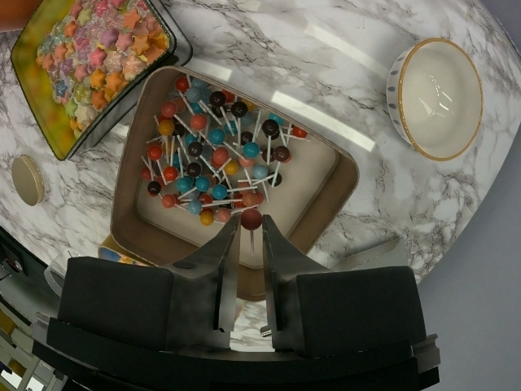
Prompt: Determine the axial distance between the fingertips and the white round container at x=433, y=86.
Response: 12.3 cm.

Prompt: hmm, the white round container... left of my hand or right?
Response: Right.

